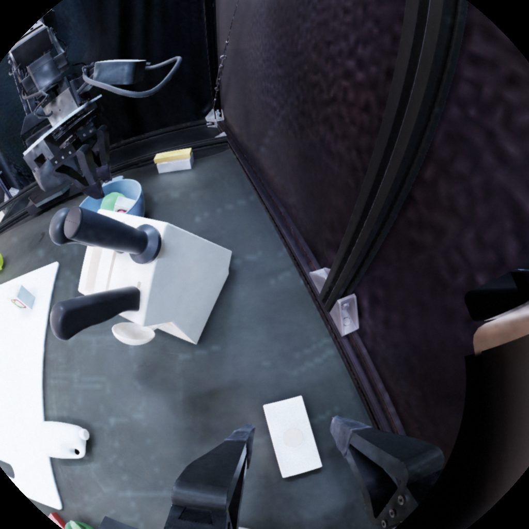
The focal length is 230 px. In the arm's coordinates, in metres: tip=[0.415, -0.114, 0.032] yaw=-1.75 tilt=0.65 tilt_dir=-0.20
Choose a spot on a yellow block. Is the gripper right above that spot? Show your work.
Yellow block: pixel (179, 159)
Going straight down, the gripper lands at: (286, 421)
Error right in the picture ~ -0.182 m
Error up in the picture ~ 0.406 m
Picture right, in the arm's axes = (cos(yaw), sin(yaw)) = (cos(-1.75), sin(-1.75)) = (-0.178, -0.984)
Picture up, in the arm's axes = (-sin(yaw), cos(yaw)) = (0.984, -0.178)
Move = error right * picture right + error up * picture up = -0.182 * (-0.178, -0.984) + 0.406 * (0.984, -0.178) = (0.432, 0.107) m
Goal = tip + move = (0.415, -0.114) + (0.432, 0.107) = (0.847, -0.007) m
Distance to move = sqrt(0.432**2 + 0.107**2) = 0.445 m
Lined up (within 0.02 m)? 0.445 >= 0.02, so no
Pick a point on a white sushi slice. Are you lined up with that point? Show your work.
White sushi slice: pixel (17, 299)
Going straight down, the gripper lands at: (286, 421)
Error right in the picture ~ -0.371 m
Error up in the picture ~ 0.081 m
Picture right, in the arm's axes = (cos(yaw), sin(yaw)) = (cos(-1.75), sin(-1.75)) = (-0.178, -0.984)
Picture up, in the arm's axes = (-sin(yaw), cos(yaw)) = (0.984, -0.178)
Move = error right * picture right + error up * picture up = -0.371 * (-0.178, -0.984) + 0.081 * (0.984, -0.178) = (0.146, 0.351) m
Goal = tip + move = (0.415, -0.114) + (0.146, 0.351) = (0.561, 0.237) m
Distance to move = sqrt(0.146**2 + 0.351**2) = 0.380 m
Lined up (within 0.02 m)? 0.380 >= 0.02, so no
